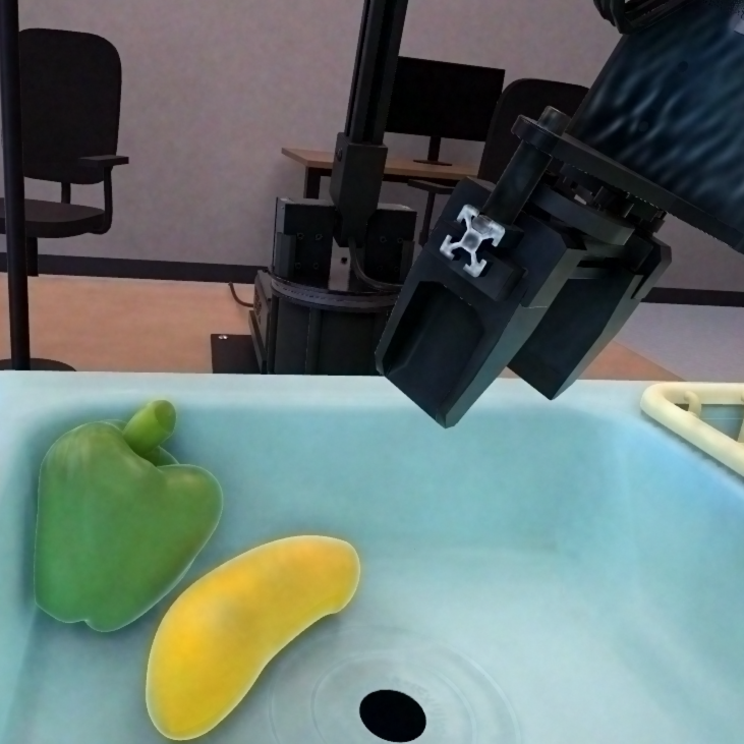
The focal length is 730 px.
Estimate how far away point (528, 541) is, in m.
0.272
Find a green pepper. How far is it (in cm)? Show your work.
Location: (137, 499)
Edge pixels: (63, 434), (160, 599)
Size in the image = sqrt((160 - 63)**2 + (599 - 434)**2) = 191 px
Real size ~ 5.3 cm
Depth = focal length * real size / size in the image = 730 * 5.3 / 191 = 20.3 cm
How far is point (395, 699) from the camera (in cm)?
22.9
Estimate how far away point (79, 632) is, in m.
0.207
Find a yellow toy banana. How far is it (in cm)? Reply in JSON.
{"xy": [203, 649], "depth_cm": 16.8}
